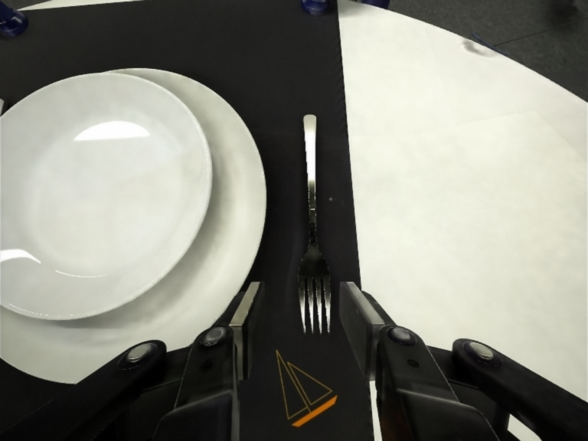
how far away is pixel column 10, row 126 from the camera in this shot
approx. 146 millimeters
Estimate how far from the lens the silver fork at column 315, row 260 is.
approx. 149 millimeters
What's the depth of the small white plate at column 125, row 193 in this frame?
approx. 149 millimeters
